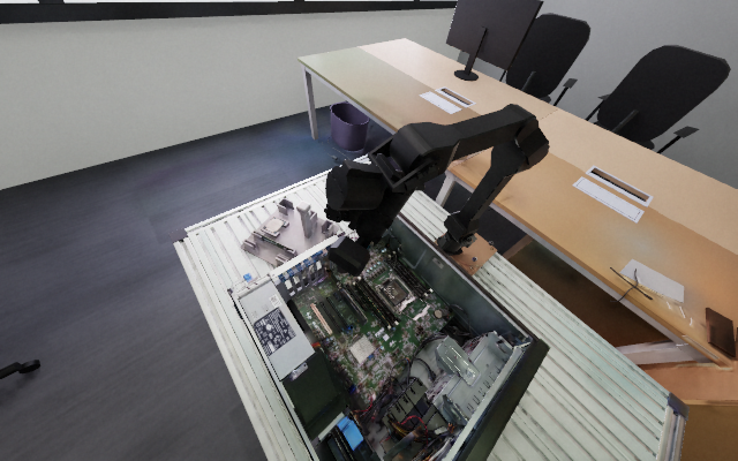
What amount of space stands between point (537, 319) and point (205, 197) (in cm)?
212.5

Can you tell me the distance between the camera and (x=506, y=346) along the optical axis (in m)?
0.43

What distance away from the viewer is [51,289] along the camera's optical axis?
1238 mm

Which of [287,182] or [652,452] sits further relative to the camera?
[287,182]

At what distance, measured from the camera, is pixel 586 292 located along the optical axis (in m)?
1.03

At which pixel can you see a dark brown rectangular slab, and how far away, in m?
(723, 329), 0.727 m

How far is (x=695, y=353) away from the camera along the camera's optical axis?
0.73 meters

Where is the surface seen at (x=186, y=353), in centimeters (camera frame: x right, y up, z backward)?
(-95.0, -63.8, -115.5)

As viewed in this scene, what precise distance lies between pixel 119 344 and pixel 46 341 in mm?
328

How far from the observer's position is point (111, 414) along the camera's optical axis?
99.4 cm

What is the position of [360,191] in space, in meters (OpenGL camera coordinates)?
(-0.011, 0.049, -0.282)

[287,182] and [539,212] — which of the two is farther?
[287,182]

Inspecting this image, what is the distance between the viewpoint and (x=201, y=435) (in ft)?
3.26

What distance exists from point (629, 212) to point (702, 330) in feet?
1.68

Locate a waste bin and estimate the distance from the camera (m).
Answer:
(344, 129), 2.101 m

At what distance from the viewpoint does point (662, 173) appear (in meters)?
1.22

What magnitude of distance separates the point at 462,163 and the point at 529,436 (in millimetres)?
1041

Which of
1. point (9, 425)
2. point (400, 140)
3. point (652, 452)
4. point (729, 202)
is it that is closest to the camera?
point (400, 140)

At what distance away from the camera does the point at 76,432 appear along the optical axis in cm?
95.0
